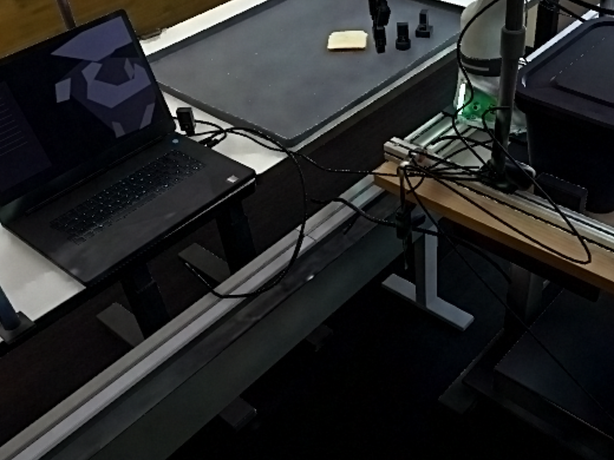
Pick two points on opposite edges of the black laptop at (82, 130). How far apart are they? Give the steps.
Real size: about 43.7 cm
Edges: (27, 47), (157, 241)
Apparent size = sqrt((157 - 27)^2 + (241 - 47)^2) = 234 px
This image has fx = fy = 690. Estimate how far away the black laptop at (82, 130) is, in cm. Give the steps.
Distance = focal length * real size / apparent size = 690 * 43.7 / 234 = 128.9 cm
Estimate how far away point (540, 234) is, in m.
1.312
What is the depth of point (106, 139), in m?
1.434
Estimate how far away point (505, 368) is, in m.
1.709
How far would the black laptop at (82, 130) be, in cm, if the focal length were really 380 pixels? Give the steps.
Distance = focal length * real size / apparent size = 380 * 43.7 / 234 = 71.0 cm
